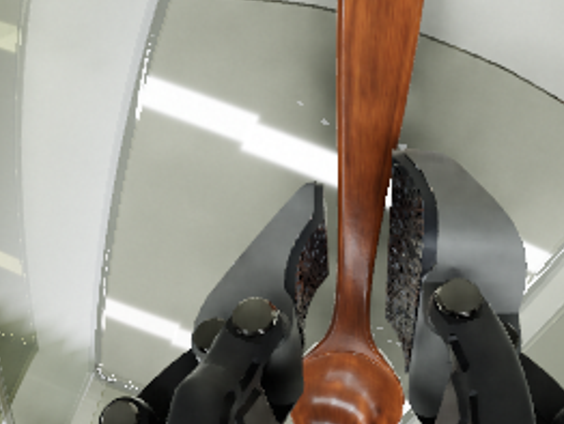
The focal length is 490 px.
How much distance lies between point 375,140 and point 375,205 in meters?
0.017

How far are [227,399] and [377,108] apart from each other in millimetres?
72

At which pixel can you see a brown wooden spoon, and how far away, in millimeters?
[373, 91], 108 millimeters

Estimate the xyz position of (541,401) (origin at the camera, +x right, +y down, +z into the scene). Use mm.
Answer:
(48, 36, 78)

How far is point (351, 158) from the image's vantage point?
117 millimetres

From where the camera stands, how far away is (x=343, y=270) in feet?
0.429

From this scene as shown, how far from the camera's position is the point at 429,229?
0.083 m

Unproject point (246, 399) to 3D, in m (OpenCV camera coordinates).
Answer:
(-0.007, 0.031, 0.077)

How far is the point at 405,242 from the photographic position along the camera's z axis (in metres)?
0.103

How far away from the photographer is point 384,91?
0.107 m

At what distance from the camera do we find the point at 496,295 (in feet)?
0.278

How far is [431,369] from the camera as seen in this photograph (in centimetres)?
8.6

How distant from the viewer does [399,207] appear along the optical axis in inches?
3.94
